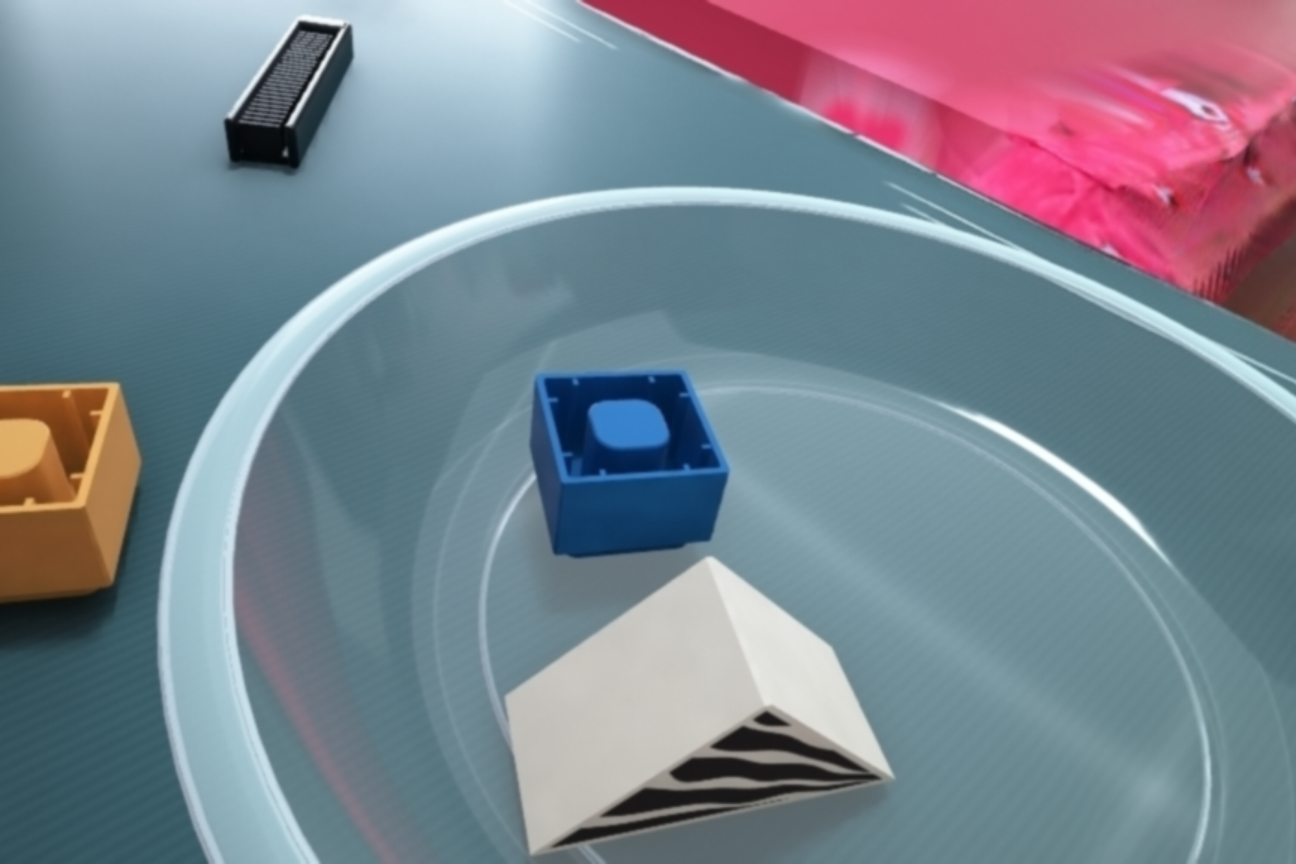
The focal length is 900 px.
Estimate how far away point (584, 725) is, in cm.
13.8
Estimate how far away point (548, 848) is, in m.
0.13
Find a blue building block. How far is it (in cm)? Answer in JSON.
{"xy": [597, 449], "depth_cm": 17.1}
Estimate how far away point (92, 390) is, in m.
0.16
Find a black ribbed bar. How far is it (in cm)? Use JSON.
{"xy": [317, 51], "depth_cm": 32.8}
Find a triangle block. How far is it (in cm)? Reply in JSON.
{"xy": [741, 687], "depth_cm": 12.6}
